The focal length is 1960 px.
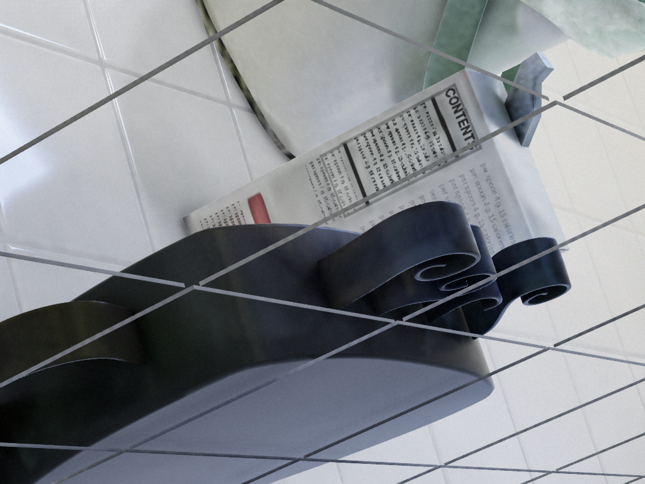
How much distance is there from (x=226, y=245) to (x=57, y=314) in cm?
5.9

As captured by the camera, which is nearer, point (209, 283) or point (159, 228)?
point (209, 283)

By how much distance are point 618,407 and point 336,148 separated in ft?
1.615

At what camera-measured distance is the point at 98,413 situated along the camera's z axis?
648mm

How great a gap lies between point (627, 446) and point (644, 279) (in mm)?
207

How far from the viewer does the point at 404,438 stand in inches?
42.09

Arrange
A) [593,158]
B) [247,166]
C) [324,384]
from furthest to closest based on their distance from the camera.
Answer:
1. [593,158]
2. [247,166]
3. [324,384]

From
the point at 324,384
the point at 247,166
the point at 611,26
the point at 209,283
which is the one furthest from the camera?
the point at 247,166

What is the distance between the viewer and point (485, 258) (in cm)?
65.8

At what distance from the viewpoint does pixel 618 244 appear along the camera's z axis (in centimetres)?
149.0

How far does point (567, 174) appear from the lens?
4.796ft

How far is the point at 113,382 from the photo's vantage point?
2.111ft

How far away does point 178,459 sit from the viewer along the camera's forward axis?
704mm

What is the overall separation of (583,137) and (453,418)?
17.89 inches

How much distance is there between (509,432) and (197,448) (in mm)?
515

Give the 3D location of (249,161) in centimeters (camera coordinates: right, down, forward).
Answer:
(-3.9, -4.3, 105.5)

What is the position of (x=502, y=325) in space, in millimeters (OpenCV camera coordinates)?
(114, 53, 1244)

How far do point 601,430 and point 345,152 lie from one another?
45.4 cm

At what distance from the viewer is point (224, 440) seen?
2.294 ft

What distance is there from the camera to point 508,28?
3.270 ft

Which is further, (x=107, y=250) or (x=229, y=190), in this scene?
(x=229, y=190)

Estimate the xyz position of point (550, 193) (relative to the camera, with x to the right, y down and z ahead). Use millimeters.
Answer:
(165, -35, 1415)
